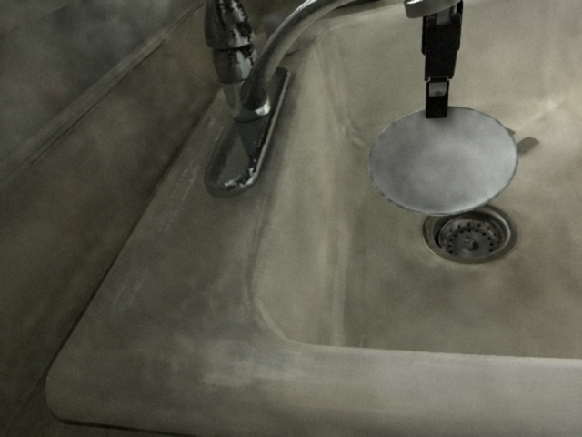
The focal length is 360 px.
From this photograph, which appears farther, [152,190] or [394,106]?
[394,106]

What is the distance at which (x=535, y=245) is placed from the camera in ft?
1.444

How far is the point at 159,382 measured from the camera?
0.202 m

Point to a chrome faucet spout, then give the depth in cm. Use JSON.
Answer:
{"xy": [297, 18], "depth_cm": 23.3}

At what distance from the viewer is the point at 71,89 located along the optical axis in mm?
334

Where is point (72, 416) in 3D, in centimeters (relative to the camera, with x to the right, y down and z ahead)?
(-12.7, 11.5, 21.2)

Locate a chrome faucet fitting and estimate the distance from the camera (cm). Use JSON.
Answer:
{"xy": [231, 15], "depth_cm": 32.7}

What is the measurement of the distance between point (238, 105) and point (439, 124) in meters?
0.217

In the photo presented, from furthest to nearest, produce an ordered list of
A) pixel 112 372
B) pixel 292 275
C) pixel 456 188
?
1. pixel 456 188
2. pixel 292 275
3. pixel 112 372

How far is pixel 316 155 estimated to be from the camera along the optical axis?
47.7 centimetres

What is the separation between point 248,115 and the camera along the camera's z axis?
0.387m

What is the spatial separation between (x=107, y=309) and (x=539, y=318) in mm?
402

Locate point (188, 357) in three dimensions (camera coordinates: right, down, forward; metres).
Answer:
(-0.059, 0.080, 0.209)

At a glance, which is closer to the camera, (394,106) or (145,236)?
(145,236)

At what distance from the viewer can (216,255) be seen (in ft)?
0.910

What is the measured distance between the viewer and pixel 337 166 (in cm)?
59.1

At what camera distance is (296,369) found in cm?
18.9

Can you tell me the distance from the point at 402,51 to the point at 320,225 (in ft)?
1.129

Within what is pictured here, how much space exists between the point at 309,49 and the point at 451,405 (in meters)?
0.518
